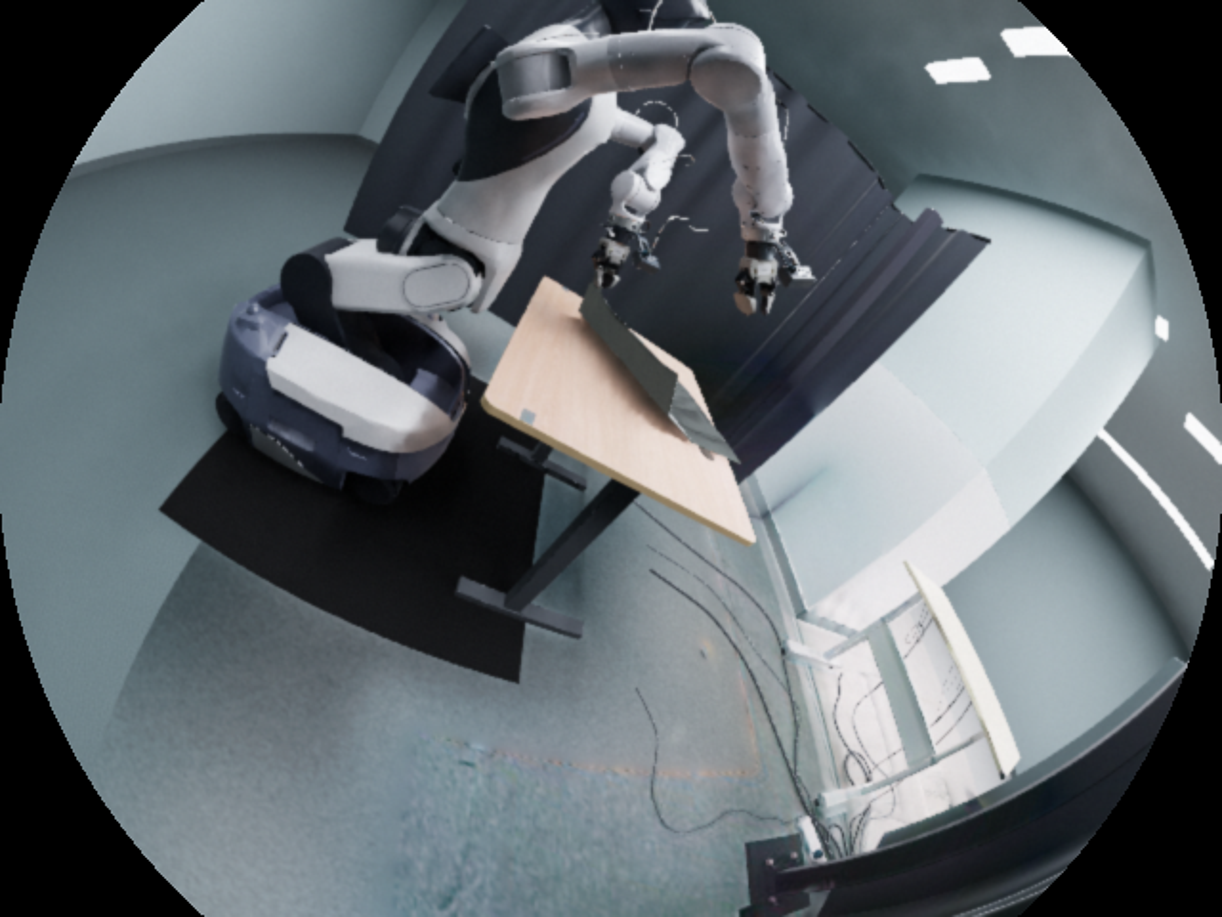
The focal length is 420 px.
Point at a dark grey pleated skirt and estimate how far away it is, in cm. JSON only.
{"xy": [653, 375], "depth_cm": 86.8}
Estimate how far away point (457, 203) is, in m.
0.705
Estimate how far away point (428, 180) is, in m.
1.706
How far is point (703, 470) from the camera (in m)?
0.899
